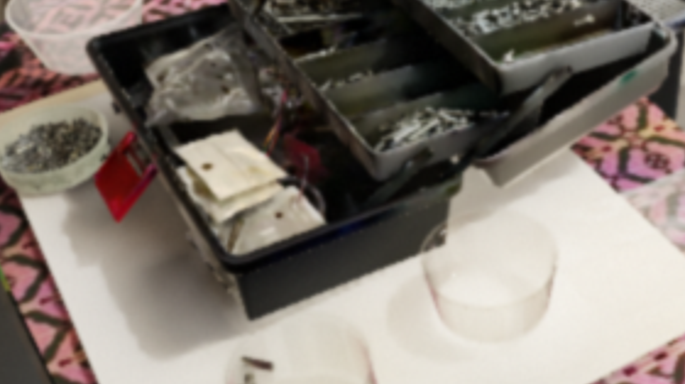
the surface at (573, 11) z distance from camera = 81.8 centimeters.
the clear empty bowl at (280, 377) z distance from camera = 73.6 centimeters.
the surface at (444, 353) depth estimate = 74.0 centimeters.
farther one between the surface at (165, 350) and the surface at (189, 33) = The surface at (189, 33).
